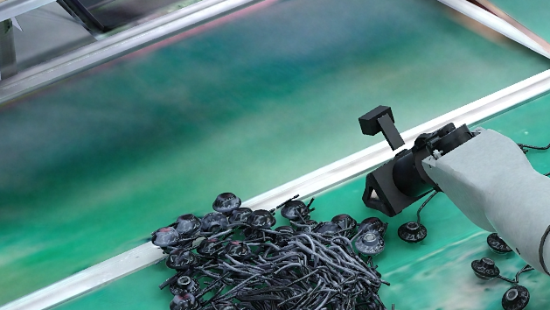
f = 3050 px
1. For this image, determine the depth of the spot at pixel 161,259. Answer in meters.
4.13 m.
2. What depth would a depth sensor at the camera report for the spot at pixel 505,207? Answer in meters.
3.83 m.
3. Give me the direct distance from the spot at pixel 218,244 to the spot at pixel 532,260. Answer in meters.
0.52 m.
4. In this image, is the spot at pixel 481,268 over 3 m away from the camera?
Yes.
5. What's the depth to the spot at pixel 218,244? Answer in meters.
4.12 m.
